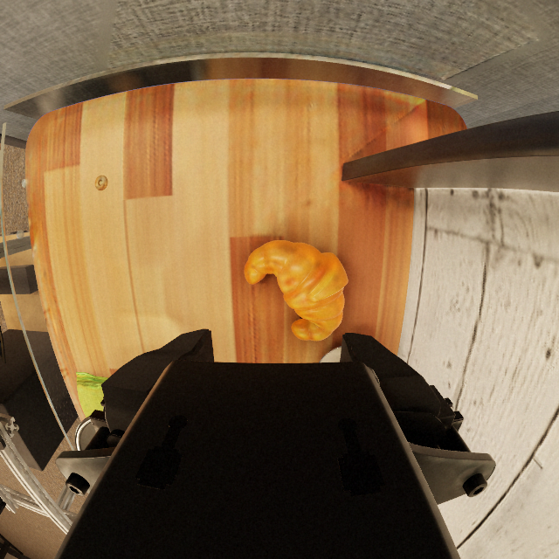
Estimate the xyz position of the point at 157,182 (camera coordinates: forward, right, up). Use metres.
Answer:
(0.139, -0.065, 0.052)

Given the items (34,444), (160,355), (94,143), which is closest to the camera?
(160,355)

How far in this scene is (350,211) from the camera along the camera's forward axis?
0.502 ft

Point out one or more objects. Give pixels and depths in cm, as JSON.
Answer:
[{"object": "orange toy croissant", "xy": [327, 279], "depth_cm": 13.4}]

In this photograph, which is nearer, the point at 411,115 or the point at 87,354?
the point at 411,115

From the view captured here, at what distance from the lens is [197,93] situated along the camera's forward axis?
0.421 feet

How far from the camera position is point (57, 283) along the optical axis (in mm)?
146

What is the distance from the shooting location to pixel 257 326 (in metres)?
0.166

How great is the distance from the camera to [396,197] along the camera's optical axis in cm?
15.3

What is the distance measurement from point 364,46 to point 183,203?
0.150 m

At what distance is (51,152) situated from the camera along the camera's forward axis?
12.5 centimetres

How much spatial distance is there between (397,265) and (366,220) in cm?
3.4

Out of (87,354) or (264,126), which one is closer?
(264,126)

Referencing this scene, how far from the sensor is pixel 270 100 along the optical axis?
13.3 centimetres

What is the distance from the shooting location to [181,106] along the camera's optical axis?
0.424 ft

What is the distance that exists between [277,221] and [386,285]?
0.076 meters

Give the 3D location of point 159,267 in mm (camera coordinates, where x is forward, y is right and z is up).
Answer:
(151, -67, 7)

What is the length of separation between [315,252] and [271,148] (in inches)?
2.34
